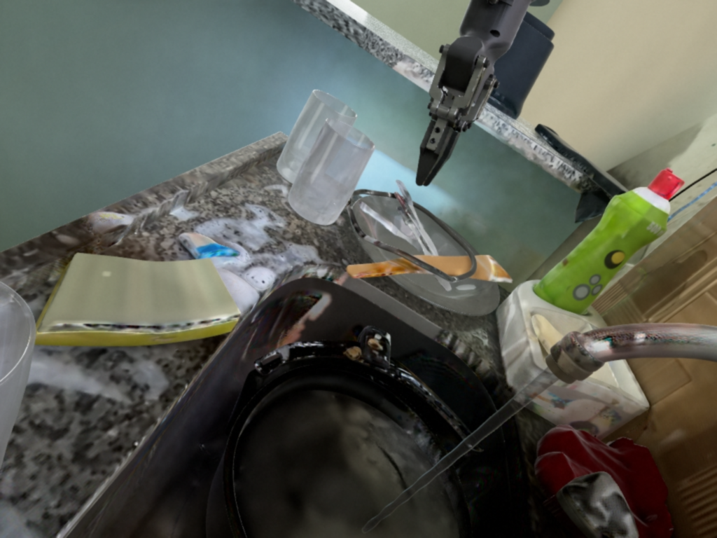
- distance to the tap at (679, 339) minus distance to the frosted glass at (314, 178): -301 mm.
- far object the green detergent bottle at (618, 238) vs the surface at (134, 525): The green detergent bottle at (618, 238).
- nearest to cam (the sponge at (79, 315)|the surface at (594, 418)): The sponge at (79, 315).
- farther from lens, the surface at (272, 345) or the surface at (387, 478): The surface at (272, 345).
